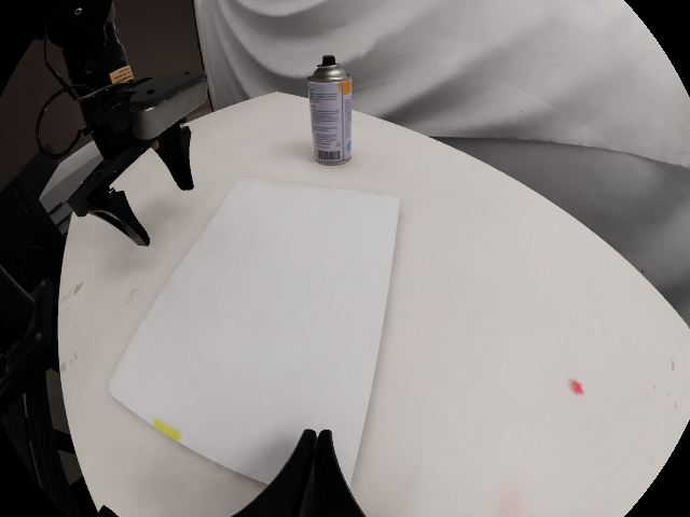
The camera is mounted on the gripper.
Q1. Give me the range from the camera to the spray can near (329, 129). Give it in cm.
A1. 33.0

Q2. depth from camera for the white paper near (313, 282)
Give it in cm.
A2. 22.8

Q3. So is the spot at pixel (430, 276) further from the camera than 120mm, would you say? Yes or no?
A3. yes

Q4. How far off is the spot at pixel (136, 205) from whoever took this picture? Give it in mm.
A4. 340

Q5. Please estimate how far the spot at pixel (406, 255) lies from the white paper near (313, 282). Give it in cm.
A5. 9.7

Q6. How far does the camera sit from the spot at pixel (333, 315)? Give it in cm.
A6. 20.7

